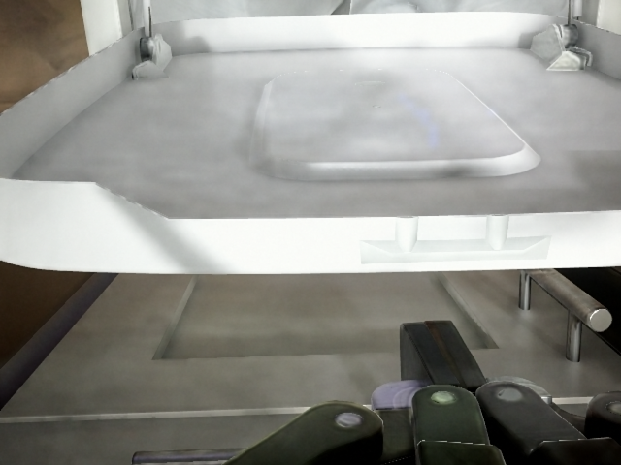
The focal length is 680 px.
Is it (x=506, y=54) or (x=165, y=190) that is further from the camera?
(x=506, y=54)

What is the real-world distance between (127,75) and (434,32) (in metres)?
0.20

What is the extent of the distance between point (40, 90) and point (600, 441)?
0.739ft

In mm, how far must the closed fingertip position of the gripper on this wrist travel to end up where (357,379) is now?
153

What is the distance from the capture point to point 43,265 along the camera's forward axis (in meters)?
0.16

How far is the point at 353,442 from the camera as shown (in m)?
0.11

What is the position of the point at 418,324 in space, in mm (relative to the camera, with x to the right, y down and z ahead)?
(26, 22, 162)

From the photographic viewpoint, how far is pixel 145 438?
0.899 ft

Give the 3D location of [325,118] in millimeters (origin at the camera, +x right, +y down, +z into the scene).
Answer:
(6, -48, 287)

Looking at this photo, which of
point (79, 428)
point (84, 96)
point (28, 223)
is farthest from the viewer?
point (84, 96)

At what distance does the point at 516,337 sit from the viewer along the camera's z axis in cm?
36.1

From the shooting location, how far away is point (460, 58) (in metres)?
0.41

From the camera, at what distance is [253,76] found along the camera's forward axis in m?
0.38

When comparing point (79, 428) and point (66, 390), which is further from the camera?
point (66, 390)

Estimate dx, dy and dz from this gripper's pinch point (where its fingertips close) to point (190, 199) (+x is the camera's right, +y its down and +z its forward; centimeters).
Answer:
(-6.6, -4.2, 3.8)

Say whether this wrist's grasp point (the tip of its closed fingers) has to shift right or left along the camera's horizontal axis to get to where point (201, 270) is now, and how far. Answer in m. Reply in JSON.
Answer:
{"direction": "left", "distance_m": 0.054}

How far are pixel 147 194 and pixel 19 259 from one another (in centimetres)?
5.6

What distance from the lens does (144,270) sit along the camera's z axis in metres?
0.16

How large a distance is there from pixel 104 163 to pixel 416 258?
134 mm

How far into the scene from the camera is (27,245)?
158 mm

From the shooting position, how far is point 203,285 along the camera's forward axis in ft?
1.61

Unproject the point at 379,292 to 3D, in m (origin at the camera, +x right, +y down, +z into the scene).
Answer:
(0.048, 0.041, 0.466)

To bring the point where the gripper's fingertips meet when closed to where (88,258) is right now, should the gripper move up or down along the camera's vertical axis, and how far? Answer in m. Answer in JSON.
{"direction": "up", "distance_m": 0.026}

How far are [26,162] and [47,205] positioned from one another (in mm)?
92

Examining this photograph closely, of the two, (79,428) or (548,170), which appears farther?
(79,428)

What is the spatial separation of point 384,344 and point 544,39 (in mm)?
202

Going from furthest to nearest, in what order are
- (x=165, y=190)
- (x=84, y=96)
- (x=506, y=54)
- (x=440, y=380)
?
(x=506, y=54) → (x=84, y=96) → (x=165, y=190) → (x=440, y=380)
